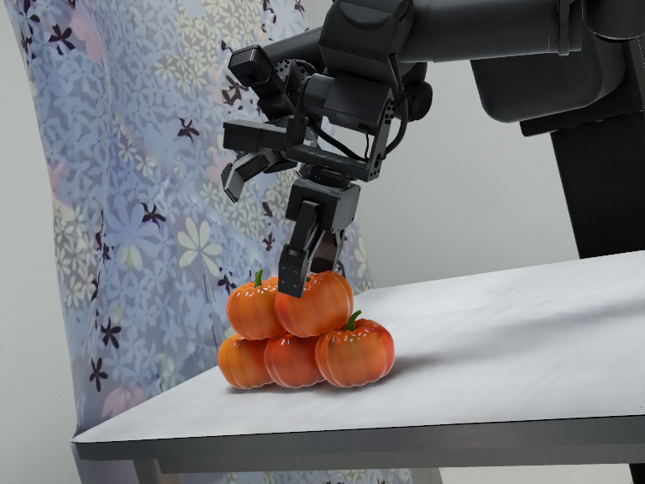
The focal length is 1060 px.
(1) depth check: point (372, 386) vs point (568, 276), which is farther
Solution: point (568, 276)
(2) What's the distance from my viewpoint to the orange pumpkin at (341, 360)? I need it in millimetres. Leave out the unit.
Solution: 1113
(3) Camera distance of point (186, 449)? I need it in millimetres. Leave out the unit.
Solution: 1117
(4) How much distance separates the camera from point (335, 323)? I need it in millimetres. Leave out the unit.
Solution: 1146
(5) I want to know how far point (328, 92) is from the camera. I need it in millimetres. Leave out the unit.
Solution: 1102
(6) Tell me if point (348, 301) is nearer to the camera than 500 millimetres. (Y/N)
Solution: N
